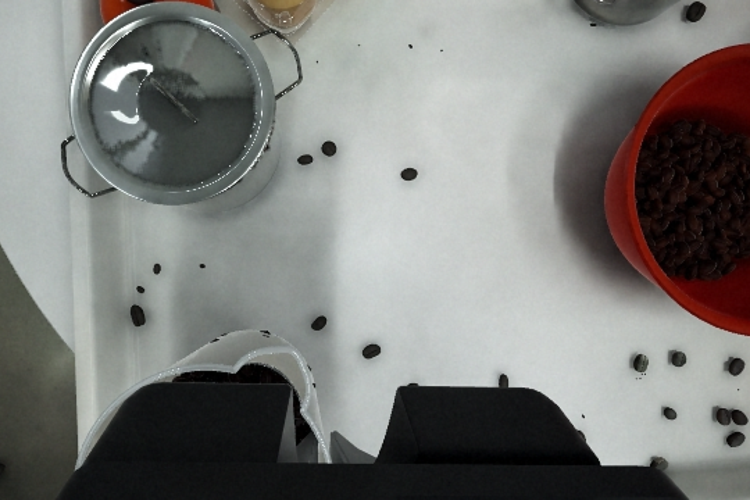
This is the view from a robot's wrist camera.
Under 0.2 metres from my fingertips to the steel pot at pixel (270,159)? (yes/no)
yes
